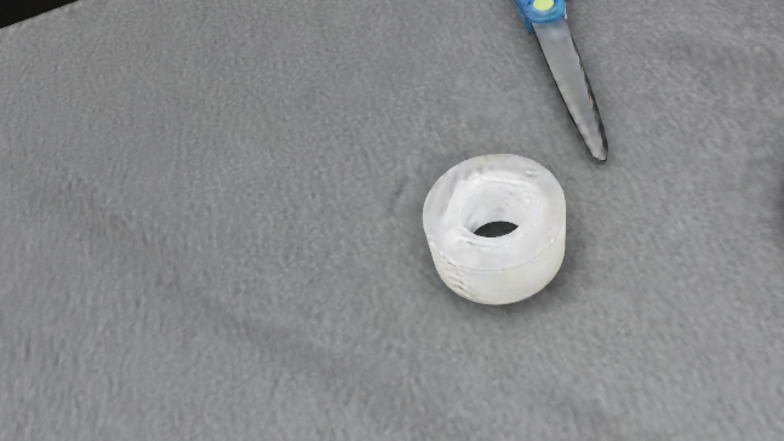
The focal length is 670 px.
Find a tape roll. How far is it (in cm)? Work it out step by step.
Position in the image: (492, 263)
Edge pixels: (494, 154), (494, 304)
Apparent size = 304 - 154 = 150 px
Actual size: about 5.9 cm
Distance = focal length * actual size / apparent size = 670 * 5.9 / 150 = 26.4 cm
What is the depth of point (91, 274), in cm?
30.1
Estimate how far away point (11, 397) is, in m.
0.275
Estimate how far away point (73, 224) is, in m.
0.317
